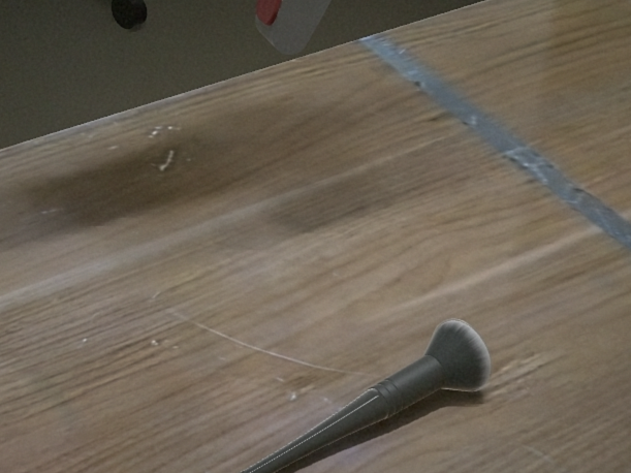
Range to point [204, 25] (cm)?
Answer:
Approx. 279.9 centimeters.
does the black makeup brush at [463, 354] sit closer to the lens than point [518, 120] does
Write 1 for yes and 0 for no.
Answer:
1
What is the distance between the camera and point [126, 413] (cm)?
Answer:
Approx. 81.6 centimeters.
